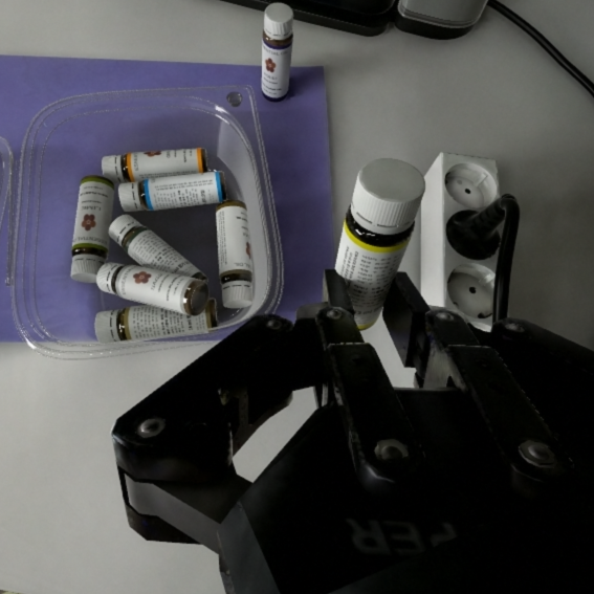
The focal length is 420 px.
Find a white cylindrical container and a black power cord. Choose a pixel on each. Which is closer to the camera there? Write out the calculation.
White cylindrical container: at (382, 253), depth ≈ 13.9 cm
Black power cord: at (512, 212), depth ≈ 22.3 cm
Comparison: 13.9 < 22.3
Closer to the camera: white cylindrical container
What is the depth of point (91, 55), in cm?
38.1
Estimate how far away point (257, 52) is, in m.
0.395
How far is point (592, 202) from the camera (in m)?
0.361
